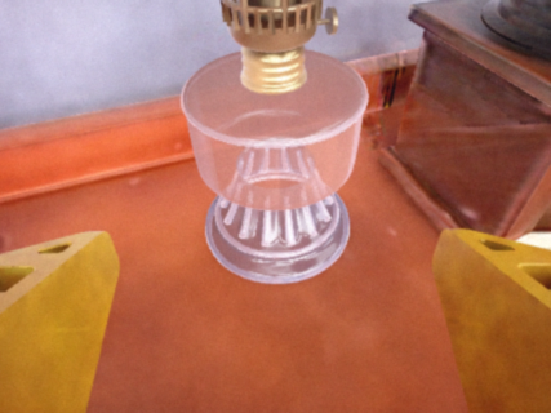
Is the brass burner @ <271, 22> or the spot at pixel <87, 284> the nearer one? spot at pixel <87, 284>
what depth is the clear glass oil lamp @ <294, 169> at
I need it in inches. 5.1
Checking: how far is the spot at pixel <462, 191> from my camera right now (inches)? 7.1
How much distance separates the camera from the spot at pixel <17, 343> (inches)? 2.6
